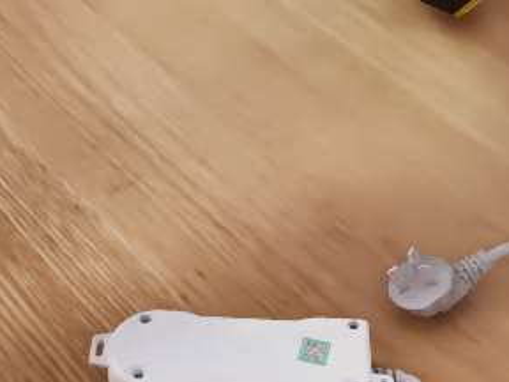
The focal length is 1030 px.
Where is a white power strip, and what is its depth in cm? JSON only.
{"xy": [322, 358], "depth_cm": 50.8}
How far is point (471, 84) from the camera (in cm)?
73.8
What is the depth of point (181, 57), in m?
0.722
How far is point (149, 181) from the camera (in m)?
0.631
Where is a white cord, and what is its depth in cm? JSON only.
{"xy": [426, 292], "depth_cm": 55.9}
